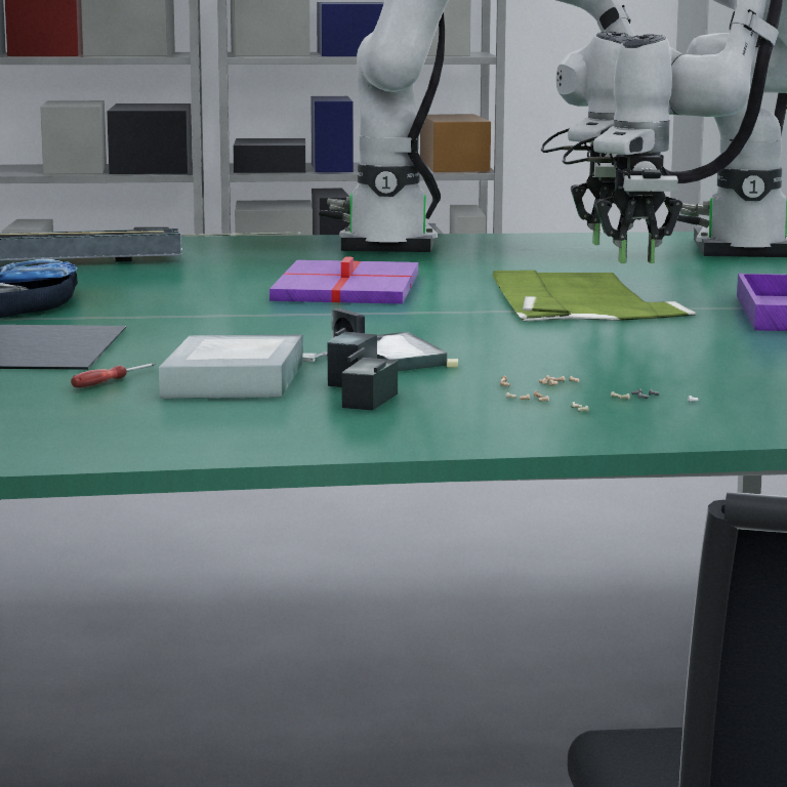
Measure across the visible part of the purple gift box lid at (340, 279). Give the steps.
Actual size ≈ 22.4 cm
Edge pixels: (279, 278), (413, 281)
Size in pixels = √((413 − 279)² + (281 − 278)²) = 134 px
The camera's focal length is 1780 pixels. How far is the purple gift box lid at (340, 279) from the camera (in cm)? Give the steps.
Distance from the camera = focal length × actual size / size in pixels = 1780 × 22.4 / 134 = 297.6 cm
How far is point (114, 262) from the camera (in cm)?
322.7
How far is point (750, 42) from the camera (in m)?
2.81
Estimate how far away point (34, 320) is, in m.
2.71
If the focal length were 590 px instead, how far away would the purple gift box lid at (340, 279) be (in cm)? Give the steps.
Distance from the camera = focal length × actual size / size in pixels = 590 × 22.4 / 134 = 98.6 cm
